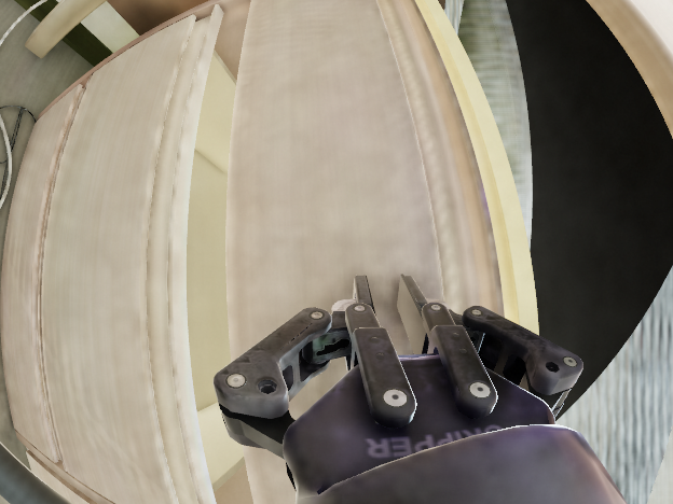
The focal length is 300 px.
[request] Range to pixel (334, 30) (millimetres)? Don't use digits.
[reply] Two hundred thirty millimetres
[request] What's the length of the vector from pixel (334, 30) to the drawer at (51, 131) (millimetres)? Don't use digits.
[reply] Four hundred ninety-three millimetres
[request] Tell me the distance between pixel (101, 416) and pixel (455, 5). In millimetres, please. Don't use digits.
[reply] Seven hundred forty-five millimetres
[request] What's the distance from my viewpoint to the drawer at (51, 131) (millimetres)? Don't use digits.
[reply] Three hundred ten millimetres
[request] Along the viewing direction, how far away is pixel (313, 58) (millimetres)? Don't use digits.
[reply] Two hundred twenty-seven millimetres
